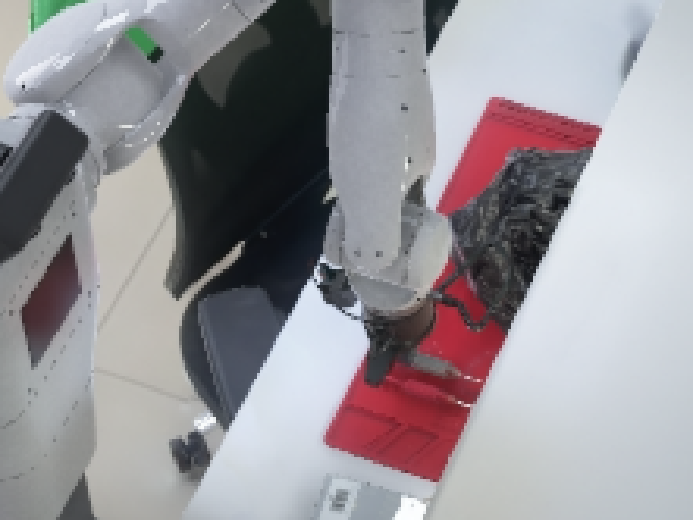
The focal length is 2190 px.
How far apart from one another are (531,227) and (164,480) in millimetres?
1120

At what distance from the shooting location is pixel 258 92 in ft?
8.646

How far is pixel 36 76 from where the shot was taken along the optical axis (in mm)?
1862

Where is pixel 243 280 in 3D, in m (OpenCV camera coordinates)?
(-0.131, 0.026, 2.772)

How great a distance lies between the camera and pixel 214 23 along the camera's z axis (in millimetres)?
1884

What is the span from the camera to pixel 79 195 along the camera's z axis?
180.1cm

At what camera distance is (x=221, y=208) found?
2660mm

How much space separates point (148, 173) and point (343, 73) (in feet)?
5.329

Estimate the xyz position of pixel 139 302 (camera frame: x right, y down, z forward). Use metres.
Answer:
(-0.317, 0.065, 3.362)

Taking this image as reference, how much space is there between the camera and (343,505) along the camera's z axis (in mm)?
2116

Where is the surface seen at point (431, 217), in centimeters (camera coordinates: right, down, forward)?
(7.6, -3.8, 196.5)

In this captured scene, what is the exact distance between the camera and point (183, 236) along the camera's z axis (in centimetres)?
260.8

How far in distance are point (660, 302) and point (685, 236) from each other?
0.228ft

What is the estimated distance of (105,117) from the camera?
1.875 metres

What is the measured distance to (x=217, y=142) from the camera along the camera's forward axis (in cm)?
259.3
